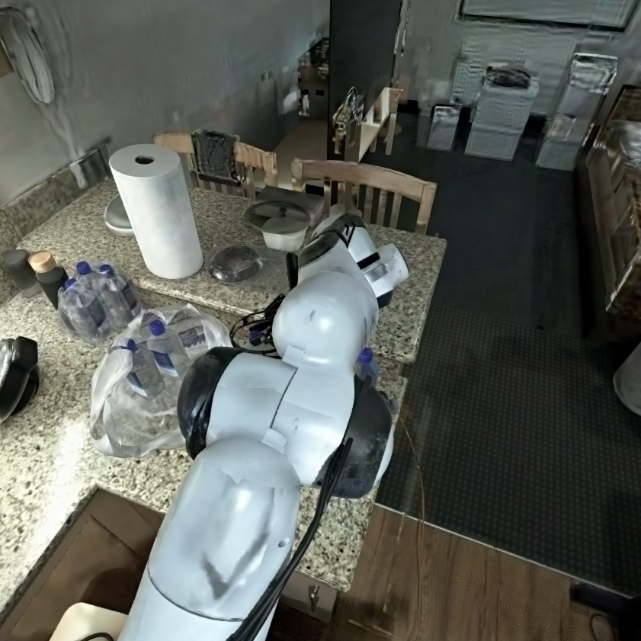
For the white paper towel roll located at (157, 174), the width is 15.5 centimetres.
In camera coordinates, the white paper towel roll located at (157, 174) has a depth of 92.1 centimetres.
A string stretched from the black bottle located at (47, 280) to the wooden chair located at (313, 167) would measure 85.0 centimetres.
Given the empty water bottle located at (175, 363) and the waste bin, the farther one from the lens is the waste bin.
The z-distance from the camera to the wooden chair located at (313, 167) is 137.7 centimetres.
